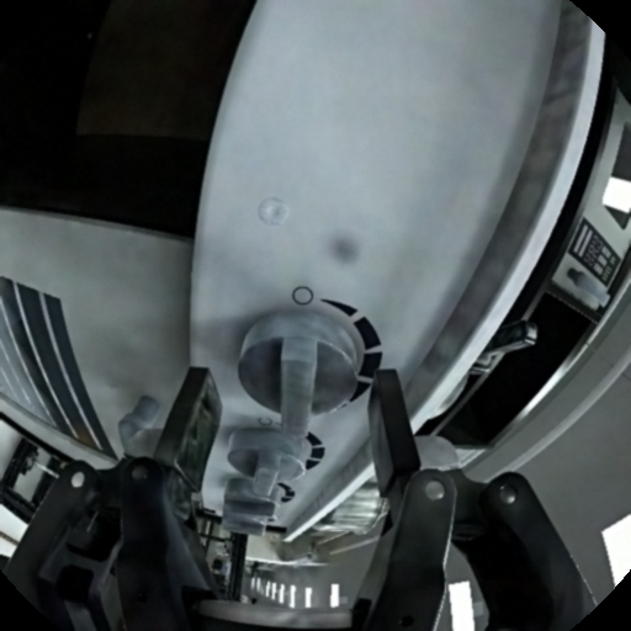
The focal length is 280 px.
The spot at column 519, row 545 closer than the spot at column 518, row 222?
Yes.

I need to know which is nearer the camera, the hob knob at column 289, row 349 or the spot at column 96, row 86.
The hob knob at column 289, row 349.

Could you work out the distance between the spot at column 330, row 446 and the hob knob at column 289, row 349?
About 89 millimetres.

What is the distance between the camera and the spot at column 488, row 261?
About 78 millimetres.

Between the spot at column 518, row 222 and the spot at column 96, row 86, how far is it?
About 490 millimetres.

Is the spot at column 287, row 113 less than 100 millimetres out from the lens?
Yes.

